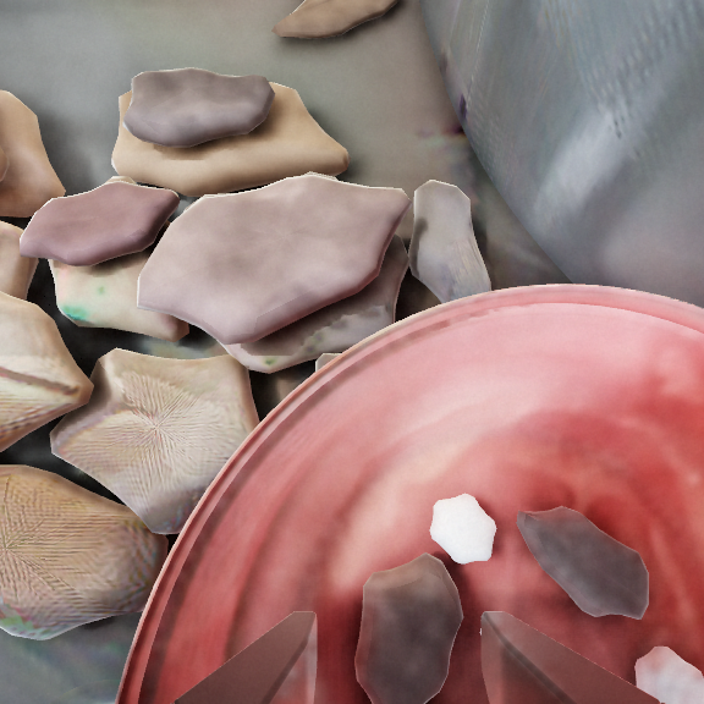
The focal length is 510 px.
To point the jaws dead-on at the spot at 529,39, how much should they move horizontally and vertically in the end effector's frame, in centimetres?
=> The sideways and vertical offset from the gripper's axis to the spot at 529,39 is 2.6 cm to the right and 11.2 cm up.
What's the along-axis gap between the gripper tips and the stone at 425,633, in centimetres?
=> 0.7 cm forward.
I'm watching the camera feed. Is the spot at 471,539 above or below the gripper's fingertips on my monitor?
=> In the frame, the spot at 471,539 is above the gripper's fingertips.
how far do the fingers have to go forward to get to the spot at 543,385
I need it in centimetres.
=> Close to 2.3 cm.
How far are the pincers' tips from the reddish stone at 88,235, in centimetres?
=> Estimated at 9.8 cm.
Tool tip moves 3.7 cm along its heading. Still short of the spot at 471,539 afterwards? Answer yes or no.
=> no
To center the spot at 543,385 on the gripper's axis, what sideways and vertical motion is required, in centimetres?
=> To line the gripper up with the spot at 543,385 in its own frame, it should move 3.4 cm to the right and 4.4 cm up.
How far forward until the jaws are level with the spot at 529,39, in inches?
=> Approximately 0.3 in.
